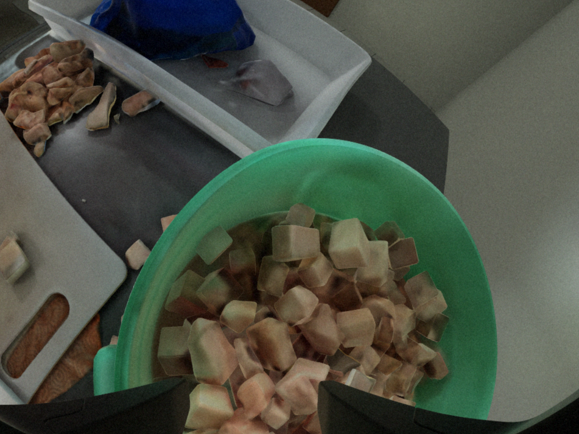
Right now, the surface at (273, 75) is 35.7 centimeters from the gripper tips.
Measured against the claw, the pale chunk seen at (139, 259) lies left.
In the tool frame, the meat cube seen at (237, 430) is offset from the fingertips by 1.1 centimeters to the left, 4.2 centimeters down and 4.5 centimeters forward.
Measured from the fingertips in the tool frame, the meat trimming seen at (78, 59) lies 22.8 centimeters to the left, 27.8 centimeters up and 13.2 centimeters forward.
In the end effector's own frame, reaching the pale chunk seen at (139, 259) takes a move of 10.8 centimeters to the left, 4.3 centimeters up and 14.9 centimeters forward.
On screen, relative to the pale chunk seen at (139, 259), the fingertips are lower.
